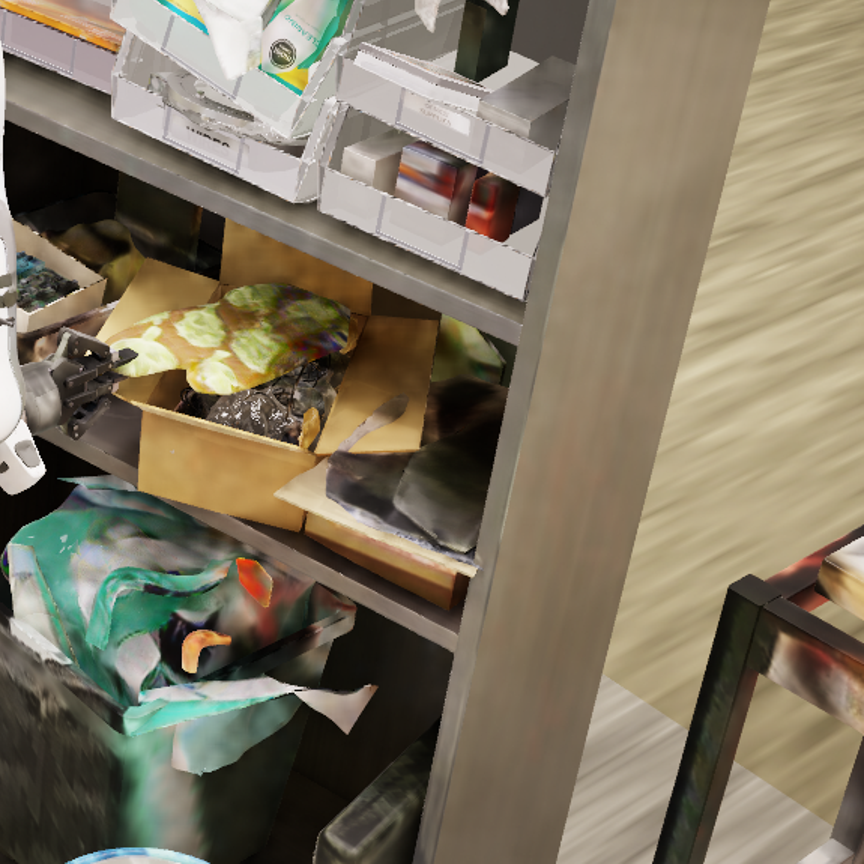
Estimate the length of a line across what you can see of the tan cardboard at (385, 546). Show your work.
True size ≈ 22.5 cm
Edges: (295, 477), (458, 602)
Size in the image = √((458 - 295)² + (602 - 477)²) = 205 px
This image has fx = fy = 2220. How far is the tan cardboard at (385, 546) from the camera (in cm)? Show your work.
Depth = focal length · true size / size in the image = 2220 · 22.5 / 205 = 243.7 cm
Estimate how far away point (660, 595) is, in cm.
379.4
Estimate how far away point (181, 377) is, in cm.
264.4
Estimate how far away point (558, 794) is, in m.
2.838
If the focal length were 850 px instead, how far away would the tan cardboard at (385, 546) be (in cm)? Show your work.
Depth = focal length · true size / size in the image = 850 · 22.5 / 205 = 93.3 cm
